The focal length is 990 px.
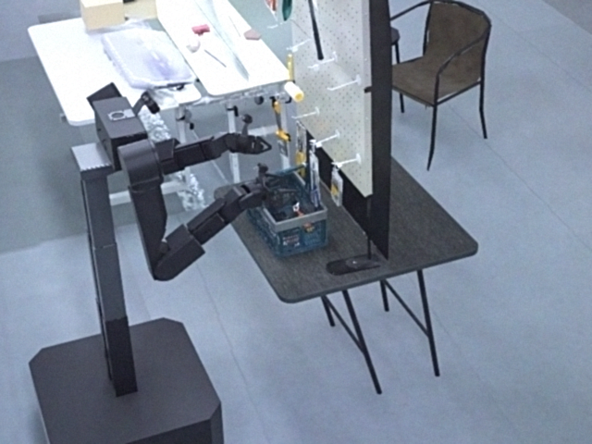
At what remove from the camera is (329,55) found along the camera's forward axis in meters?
3.247

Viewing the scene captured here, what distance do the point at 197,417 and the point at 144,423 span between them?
0.184 m

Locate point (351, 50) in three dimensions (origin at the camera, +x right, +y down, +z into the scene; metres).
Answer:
(0.172, -0.528, 3.054)

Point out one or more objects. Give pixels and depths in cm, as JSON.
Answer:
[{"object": "scissors", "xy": [314, 159], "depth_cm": 338.8}, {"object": "paint roller", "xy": [297, 92], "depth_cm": 336.7}, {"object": "yellow pliers", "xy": [301, 143], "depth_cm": 352.6}]

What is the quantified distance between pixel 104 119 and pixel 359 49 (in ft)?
2.657

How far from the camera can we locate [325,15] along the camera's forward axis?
318.4 cm

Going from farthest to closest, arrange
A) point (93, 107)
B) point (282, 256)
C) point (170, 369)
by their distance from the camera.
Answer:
point (170, 369) → point (282, 256) → point (93, 107)

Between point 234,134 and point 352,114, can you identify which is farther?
point 234,134

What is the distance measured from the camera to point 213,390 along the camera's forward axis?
11.834ft

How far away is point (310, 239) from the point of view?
11.432 ft

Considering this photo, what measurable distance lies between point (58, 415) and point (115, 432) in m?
0.227

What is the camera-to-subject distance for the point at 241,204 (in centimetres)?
313.9

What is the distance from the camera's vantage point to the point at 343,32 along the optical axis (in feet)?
10.096

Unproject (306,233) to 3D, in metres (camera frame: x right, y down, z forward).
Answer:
(0.037, 0.040, 3.464)

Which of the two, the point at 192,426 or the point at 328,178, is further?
the point at 328,178

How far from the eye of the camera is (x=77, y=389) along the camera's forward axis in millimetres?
3618

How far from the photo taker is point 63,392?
3.607m

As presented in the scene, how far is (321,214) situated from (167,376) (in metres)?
0.855
